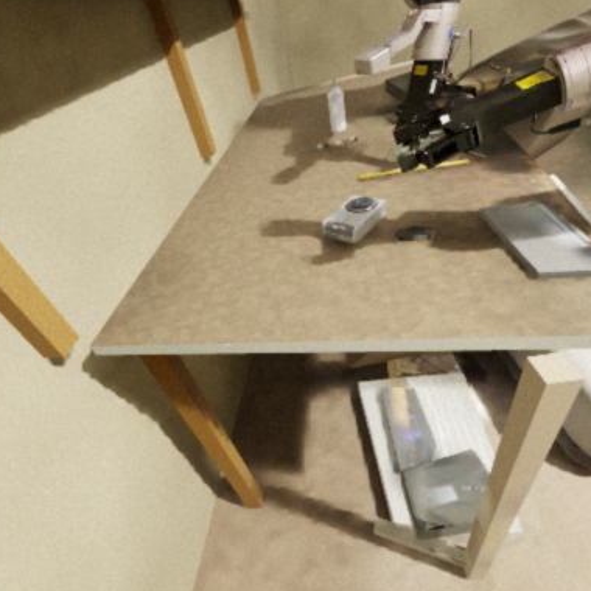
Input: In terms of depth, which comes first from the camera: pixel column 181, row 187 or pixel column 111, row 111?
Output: Pixel column 111, row 111.
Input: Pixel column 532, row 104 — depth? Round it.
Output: 37 cm.
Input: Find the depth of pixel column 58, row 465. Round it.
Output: 51 cm.
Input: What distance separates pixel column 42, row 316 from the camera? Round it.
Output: 45 cm.
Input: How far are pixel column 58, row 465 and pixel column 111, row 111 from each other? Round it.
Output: 66 cm.
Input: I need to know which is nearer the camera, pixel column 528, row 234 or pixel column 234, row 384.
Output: Pixel column 528, row 234.
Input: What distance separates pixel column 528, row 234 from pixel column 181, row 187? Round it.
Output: 78 cm.
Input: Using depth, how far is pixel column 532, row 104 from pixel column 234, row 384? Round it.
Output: 108 cm.
